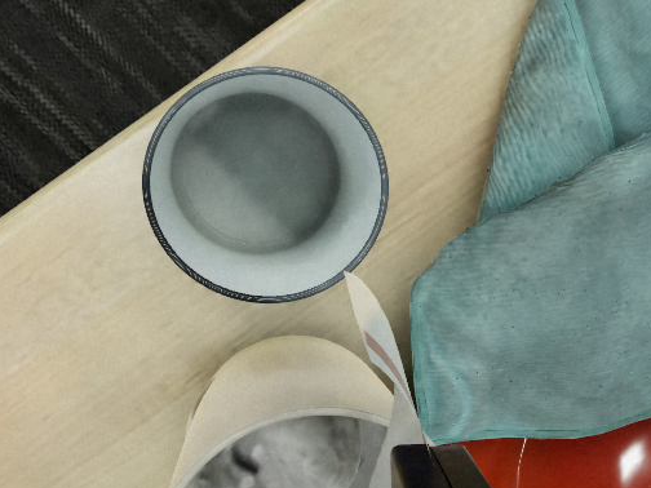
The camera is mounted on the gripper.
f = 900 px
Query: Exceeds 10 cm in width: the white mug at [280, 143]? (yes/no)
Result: No.
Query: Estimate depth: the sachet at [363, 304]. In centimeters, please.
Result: 19.7 cm.
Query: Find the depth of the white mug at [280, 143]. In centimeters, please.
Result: 35.8 cm.
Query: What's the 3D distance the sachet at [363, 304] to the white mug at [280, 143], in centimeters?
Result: 17.1 cm.
